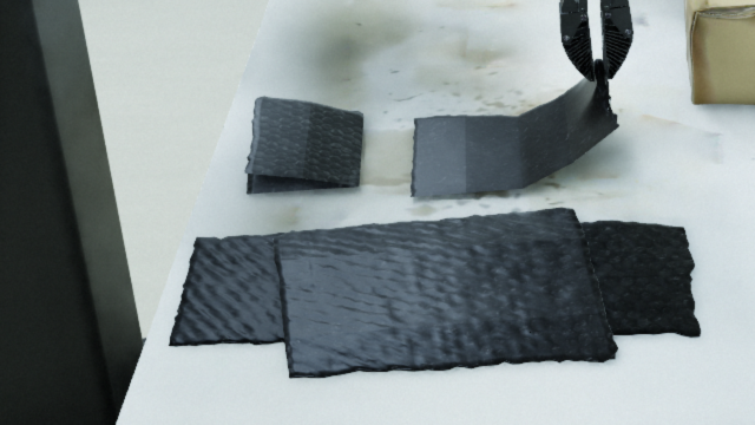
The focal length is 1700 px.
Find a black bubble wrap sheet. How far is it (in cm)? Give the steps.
Location: (441, 162)
Opposite edges: (410, 172), (611, 106)
Size in the image = sqrt((611 - 410)**2 + (172 - 106)**2) = 212 px
Actual size ~ 19.4 cm
Depth = focal length * actual size / size in the image = 1700 * 19.4 / 212 = 155.6 cm
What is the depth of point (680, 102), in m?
1.661
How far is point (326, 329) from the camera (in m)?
1.379
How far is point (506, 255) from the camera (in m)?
1.446
